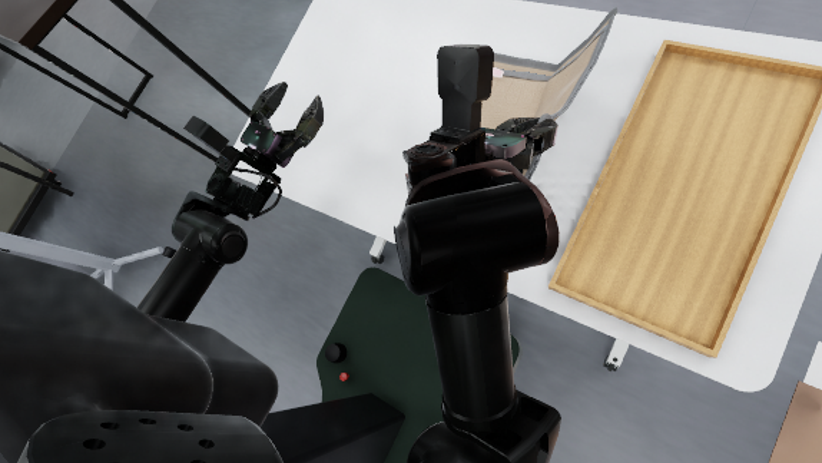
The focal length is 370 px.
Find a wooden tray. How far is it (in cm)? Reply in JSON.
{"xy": [729, 135], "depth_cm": 61.5}
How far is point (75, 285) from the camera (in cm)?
34.1
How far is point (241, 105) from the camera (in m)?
1.890
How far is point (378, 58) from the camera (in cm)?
86.8
